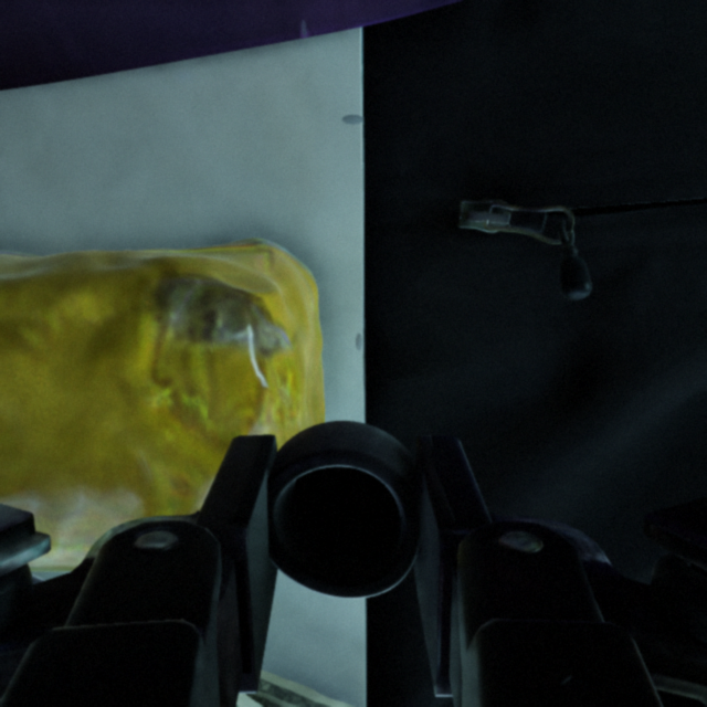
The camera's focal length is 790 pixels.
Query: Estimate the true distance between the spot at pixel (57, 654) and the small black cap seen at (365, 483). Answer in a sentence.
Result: The vector from the spot at pixel (57, 654) to the small black cap seen at (365, 483) has a length of 3.0 in.
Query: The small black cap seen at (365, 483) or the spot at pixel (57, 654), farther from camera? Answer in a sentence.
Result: Of the small black cap seen at (365, 483) and the spot at pixel (57, 654), the camera is farther from the small black cap seen at (365, 483).
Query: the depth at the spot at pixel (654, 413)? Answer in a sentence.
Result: The spot at pixel (654, 413) appears at a camera distance of 8.4 in.
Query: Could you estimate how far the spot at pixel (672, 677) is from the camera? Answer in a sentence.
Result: Judging by eye, the spot at pixel (672, 677) is 2.8 in from the camera.
